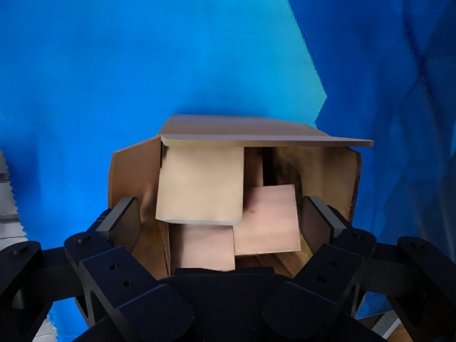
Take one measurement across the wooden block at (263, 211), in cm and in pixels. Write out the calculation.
Physical size ~ 4.8 cm
Edges: (262, 186), (267, 252)
Apparent size = sqrt((267 - 262)**2 + (252 - 186)**2) = 66 px
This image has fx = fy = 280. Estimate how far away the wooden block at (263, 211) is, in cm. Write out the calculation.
Depth = focal length * physical size / apparent size = 280 * 4.8 / 66 = 20.4 cm
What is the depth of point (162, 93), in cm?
27.0
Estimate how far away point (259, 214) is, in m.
0.207
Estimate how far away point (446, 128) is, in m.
0.398
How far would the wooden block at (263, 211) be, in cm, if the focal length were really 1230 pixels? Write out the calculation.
Depth = focal length * physical size / apparent size = 1230 * 4.8 / 66 = 89.5 cm
